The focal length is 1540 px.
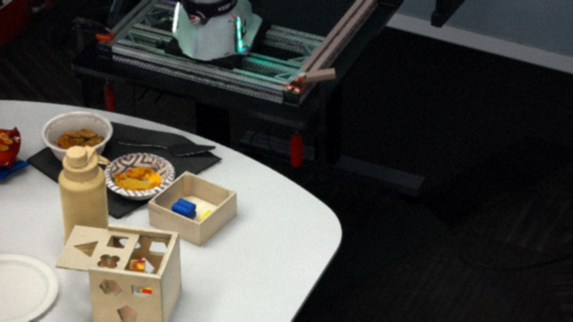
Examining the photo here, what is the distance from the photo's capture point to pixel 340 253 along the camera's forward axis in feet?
14.054

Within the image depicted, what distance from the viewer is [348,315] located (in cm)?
408.5

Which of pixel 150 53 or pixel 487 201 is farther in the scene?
pixel 487 201

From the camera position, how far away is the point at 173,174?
129.22 inches

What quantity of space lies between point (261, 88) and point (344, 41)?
0.273 metres

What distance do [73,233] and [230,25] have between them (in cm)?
69.3

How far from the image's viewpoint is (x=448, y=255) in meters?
4.289

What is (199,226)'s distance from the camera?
3.116m

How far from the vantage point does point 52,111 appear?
139.55 inches

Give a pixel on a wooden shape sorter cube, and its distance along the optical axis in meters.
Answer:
[109,306], 2.919 meters

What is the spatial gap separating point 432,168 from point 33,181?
1.622 m

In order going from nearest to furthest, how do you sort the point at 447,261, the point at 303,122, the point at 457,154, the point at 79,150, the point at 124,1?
the point at 79,150, the point at 303,122, the point at 124,1, the point at 447,261, the point at 457,154

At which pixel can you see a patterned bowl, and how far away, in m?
[156, 164], 3.333 m

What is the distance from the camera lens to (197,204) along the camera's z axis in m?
3.257

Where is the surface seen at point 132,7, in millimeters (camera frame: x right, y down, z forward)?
(-370, -370, 3724)

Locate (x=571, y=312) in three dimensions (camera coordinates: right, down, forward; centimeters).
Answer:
(75.7, 40.3, 409.8)

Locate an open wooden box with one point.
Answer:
(217,193)

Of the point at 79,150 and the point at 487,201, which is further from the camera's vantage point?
the point at 487,201

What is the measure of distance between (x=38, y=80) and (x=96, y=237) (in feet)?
6.965

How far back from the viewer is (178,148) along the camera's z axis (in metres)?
3.413
